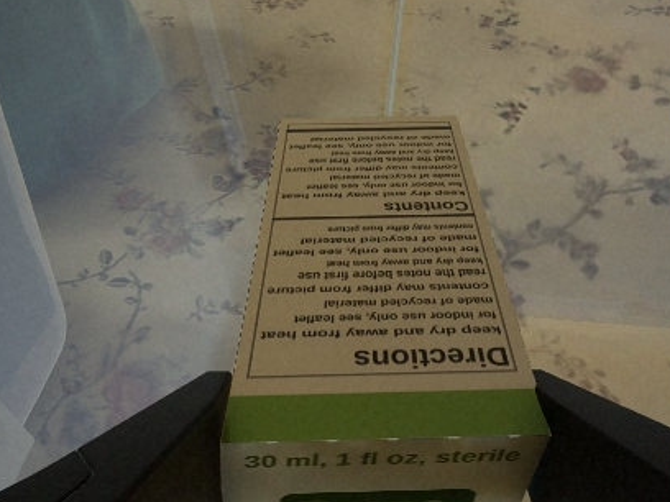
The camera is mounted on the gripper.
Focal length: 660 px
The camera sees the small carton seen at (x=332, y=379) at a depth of 97mm.
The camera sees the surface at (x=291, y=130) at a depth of 164mm.
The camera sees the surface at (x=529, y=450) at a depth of 90mm.
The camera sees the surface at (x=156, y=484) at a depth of 69mm.
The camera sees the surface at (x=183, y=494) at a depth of 77mm.
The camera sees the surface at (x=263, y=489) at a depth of 93mm.
